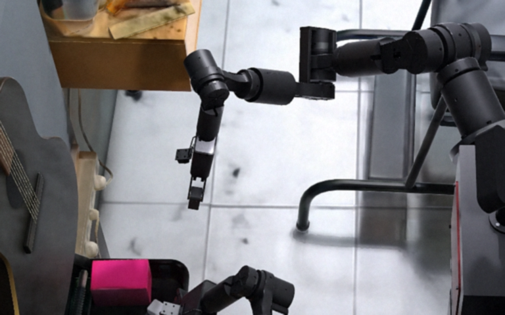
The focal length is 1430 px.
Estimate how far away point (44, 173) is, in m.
2.503
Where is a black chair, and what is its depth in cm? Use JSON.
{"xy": [392, 98], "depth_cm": 385.1}
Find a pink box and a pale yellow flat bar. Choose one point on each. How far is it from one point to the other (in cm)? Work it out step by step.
Pink box: pixel (123, 277), depth ≈ 304.7 cm
Pale yellow flat bar: pixel (150, 20), depth ≈ 312.1 cm
Gap in the image plane ≈ 55.7 cm
Depth gap = 312.1 - 304.7 = 7.4 cm
Straight-line distance = √(gap in the image plane² + depth gap²) = √(55.7² + 7.4²) = 56.2 cm
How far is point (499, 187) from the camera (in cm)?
234.2
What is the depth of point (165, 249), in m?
3.879
